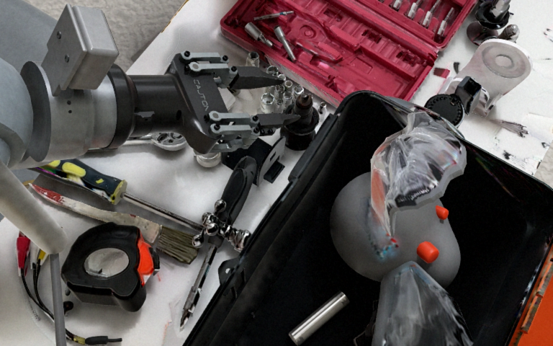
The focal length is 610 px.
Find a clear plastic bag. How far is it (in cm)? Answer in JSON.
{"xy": [399, 192], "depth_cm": 49.0}
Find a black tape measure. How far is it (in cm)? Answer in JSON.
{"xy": [98, 256], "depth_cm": 58.9}
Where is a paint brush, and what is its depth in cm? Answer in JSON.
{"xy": [179, 247], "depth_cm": 63.3}
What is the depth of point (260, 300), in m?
0.615
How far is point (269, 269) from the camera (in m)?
0.581
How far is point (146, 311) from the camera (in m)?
0.617
